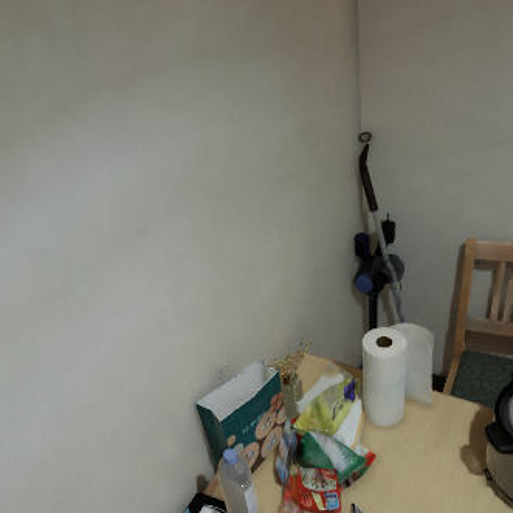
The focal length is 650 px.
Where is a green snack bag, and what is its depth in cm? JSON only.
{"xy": [318, 450], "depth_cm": 169.0}
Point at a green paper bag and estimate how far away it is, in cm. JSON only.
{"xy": [258, 428], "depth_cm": 167.8}
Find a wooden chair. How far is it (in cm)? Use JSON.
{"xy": [465, 368], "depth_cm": 231.6}
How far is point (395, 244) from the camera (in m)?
2.395
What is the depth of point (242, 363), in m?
1.818
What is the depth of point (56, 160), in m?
1.057
